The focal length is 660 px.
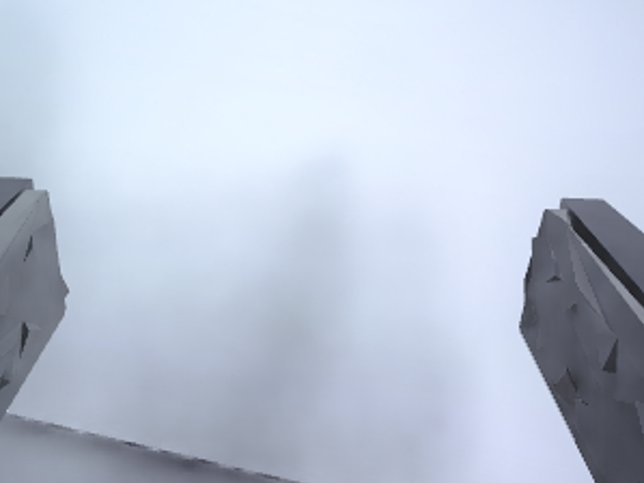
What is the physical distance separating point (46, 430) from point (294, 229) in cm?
6.6

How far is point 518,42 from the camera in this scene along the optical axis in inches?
5.12

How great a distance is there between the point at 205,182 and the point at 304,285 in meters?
0.028

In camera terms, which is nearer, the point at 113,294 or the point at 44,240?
the point at 44,240

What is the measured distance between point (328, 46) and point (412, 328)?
5.7 centimetres

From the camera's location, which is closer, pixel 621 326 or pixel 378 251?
pixel 621 326

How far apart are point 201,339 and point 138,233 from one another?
24 millimetres

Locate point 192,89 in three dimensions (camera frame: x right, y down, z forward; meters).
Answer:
(-0.025, -0.029, 0.128)

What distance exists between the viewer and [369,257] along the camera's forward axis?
128mm

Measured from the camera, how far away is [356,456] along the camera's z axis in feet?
0.418

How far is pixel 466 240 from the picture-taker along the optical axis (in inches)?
5.07

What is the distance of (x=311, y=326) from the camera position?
128mm

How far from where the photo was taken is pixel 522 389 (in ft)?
0.422

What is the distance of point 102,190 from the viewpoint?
12.7 cm

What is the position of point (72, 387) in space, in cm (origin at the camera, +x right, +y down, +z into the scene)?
(-4.8, 2.8, 12.6)

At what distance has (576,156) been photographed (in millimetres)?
130

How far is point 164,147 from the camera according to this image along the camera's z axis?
0.127 meters

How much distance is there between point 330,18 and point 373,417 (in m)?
0.077

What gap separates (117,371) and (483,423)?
2.81 inches

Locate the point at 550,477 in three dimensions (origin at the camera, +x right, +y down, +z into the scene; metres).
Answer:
(0.044, 0.045, 0.128)
